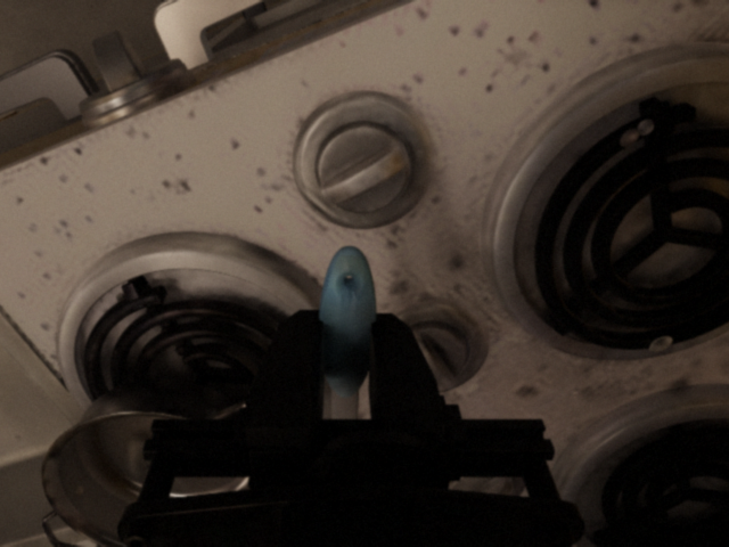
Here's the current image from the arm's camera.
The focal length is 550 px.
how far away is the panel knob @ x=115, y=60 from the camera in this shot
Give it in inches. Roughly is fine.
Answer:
9
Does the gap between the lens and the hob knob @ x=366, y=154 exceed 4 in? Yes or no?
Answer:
yes
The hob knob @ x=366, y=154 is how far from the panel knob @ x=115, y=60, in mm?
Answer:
115
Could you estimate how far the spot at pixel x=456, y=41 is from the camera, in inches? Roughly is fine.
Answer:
8
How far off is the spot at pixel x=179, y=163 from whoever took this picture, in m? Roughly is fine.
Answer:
0.21
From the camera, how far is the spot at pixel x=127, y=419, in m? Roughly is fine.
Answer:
0.25
